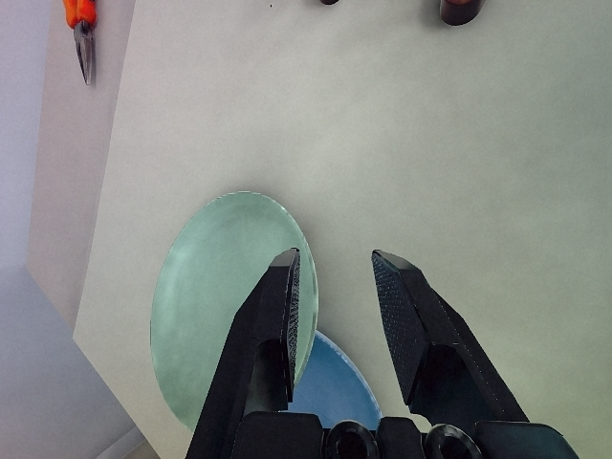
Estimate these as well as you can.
Looking through the camera, the surface at x=266, y=145 is about 227 millimeters away.
The surface at x=140, y=223 has a depth from the camera of 318 millimeters.
The picture puts the surface at x=495, y=326 at a depth of 166 millimeters.
In camera coordinates, the surface at x=241, y=325 has a depth of 62 millimeters.
From where the picture was taken, the surface at x=428, y=1 is about 164 millimeters away.
In camera coordinates, the surface at x=495, y=273 has a depth of 163 millimeters.
The 3D distance between the surface at x=495, y=273 and the surface at x=579, y=72 comes to 123 millimeters.
The distance between the lens and the surface at x=579, y=72 is 138 millimeters.
